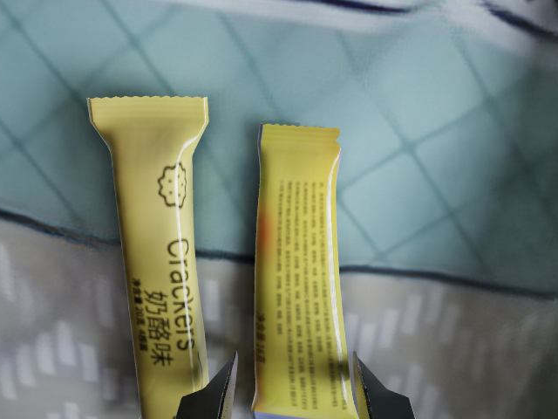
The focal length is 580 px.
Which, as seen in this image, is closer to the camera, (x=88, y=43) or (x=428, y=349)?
(x=88, y=43)

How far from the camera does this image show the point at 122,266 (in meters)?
0.185

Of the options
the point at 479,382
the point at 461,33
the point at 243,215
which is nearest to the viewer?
the point at 461,33

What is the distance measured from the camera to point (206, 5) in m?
0.163

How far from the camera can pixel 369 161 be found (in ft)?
0.545

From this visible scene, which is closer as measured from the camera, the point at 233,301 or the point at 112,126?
the point at 112,126

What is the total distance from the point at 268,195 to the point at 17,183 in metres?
0.084

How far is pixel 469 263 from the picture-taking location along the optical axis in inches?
7.18

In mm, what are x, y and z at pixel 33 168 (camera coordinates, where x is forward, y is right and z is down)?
(185, -78, -13)

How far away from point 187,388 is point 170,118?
0.276 ft

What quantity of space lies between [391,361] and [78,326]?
10.6 centimetres

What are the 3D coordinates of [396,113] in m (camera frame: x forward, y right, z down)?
(0.160, 0.033, -0.027)

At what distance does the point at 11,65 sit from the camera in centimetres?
17.3

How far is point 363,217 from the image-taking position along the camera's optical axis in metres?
0.174

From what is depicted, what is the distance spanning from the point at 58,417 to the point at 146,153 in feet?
0.365

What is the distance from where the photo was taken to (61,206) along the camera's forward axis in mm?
186

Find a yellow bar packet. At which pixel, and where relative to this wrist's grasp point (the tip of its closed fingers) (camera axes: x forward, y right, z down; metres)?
[296,338], offset (-0.014, 0.000, -0.010)

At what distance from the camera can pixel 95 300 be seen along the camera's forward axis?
190 mm
